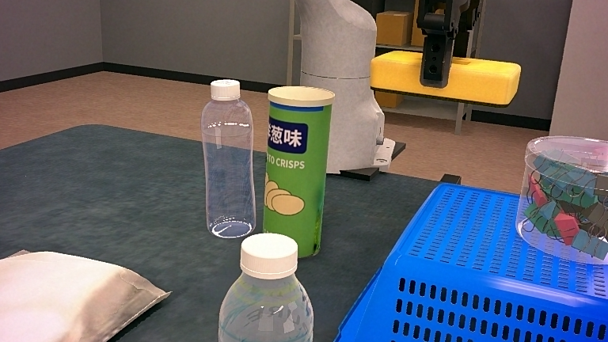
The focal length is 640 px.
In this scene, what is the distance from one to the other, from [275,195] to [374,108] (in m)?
0.357

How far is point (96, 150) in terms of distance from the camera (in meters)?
1.024

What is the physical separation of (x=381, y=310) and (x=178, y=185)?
47.5 cm

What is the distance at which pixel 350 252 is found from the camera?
2.343 feet

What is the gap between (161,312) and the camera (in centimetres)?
57.6

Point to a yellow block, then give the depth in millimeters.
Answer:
(465,76), 488 millimeters

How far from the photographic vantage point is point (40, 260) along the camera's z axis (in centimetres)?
56.6

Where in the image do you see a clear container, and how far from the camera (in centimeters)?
(555, 226), 48.0 centimeters

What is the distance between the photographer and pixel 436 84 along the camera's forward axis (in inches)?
19.55

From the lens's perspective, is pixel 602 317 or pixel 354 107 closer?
pixel 602 317

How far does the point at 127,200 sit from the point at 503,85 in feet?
1.714

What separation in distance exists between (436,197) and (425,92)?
138mm

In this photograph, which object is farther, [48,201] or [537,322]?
[48,201]

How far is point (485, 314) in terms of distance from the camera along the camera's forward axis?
1.493 ft

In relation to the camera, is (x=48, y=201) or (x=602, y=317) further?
(x=48, y=201)

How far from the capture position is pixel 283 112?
64.0 centimetres

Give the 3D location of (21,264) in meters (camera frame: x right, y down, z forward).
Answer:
(-0.242, 0.080, 0.549)

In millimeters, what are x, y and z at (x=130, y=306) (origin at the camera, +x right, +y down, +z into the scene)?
(-149, 116, 550)

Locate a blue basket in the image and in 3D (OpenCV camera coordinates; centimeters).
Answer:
[454, 271], at (10.9, 7.3, 46.4)

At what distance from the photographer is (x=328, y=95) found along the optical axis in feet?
2.164

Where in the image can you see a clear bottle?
[228,123]

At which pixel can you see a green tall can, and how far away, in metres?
[306,129], 0.641 metres
